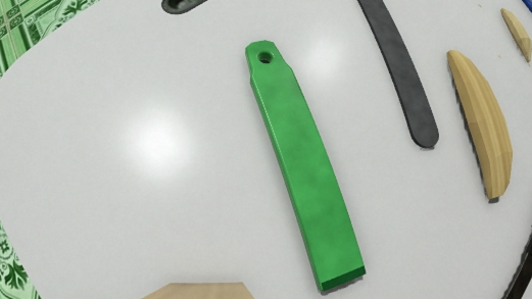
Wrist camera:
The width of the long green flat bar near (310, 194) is 34 mm.
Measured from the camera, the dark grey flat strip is 226 mm away.
